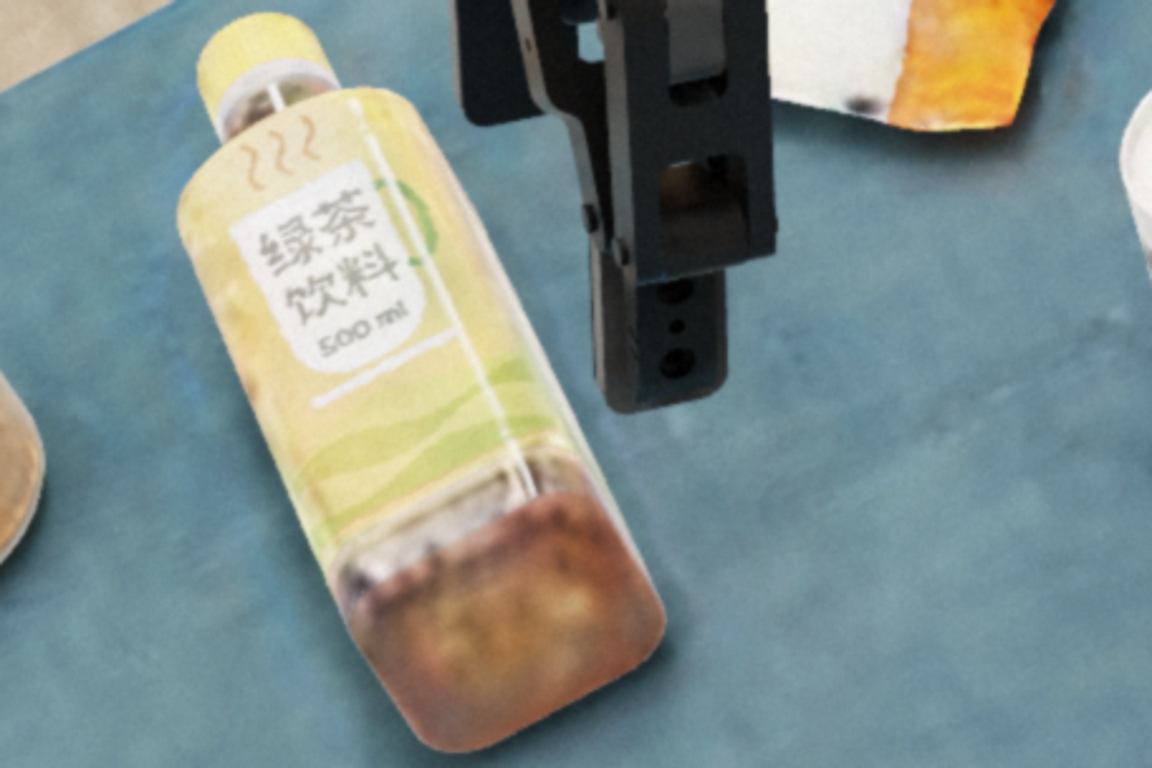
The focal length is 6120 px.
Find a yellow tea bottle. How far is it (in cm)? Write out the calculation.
Pixel: (382, 448)
Edges: (273, 453), (532, 329)
Apparent size = sqrt((532 - 273)^2 + (453 - 329)^2) = 287 px
True size: about 6.3 cm
Distance = focal length * true size / apparent size = 6120 * 6.3 / 287 = 134.3 cm
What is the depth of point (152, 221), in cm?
144.9
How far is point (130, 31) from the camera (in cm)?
149.5
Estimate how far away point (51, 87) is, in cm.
149.2
